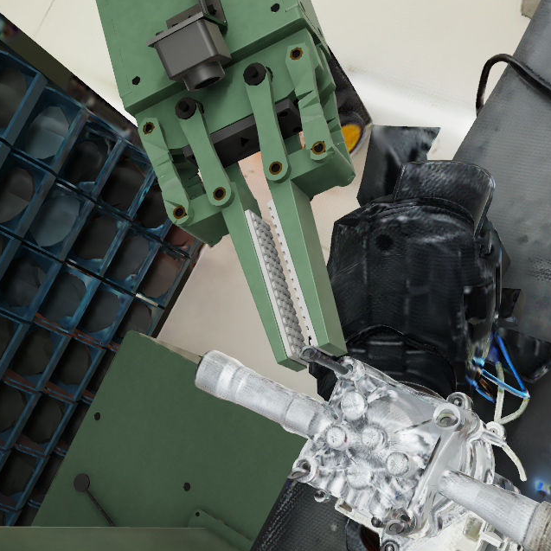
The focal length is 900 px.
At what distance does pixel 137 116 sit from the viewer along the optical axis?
0.413 m

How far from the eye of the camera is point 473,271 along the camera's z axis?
0.544 metres

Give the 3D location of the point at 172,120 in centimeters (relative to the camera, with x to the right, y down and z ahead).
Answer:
(-4.7, -7.0, 40.5)

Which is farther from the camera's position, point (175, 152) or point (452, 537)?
point (452, 537)

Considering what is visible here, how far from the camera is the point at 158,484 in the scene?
4.354 feet

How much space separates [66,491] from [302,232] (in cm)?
112.9

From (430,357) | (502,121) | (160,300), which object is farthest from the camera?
(160,300)

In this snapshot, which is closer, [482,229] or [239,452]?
[482,229]

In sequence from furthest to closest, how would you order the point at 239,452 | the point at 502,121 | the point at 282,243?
the point at 239,452
the point at 502,121
the point at 282,243

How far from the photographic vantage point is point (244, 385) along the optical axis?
1.368 ft

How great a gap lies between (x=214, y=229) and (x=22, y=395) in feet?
3.774

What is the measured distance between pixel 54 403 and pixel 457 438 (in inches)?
49.55

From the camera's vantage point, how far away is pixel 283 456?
1264 mm

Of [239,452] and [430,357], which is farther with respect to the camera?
[239,452]

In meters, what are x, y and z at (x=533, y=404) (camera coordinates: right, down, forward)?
(0.173, 0.087, 0.606)

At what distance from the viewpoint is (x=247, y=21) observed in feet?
1.289

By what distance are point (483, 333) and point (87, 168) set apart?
0.954 metres

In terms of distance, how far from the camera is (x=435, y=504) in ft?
1.345

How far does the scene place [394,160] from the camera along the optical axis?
0.527m

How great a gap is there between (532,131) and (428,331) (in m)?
0.174

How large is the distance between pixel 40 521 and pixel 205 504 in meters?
0.288

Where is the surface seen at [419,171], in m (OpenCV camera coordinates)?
(0.082, -0.059, 0.509)

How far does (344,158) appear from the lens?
1.255ft
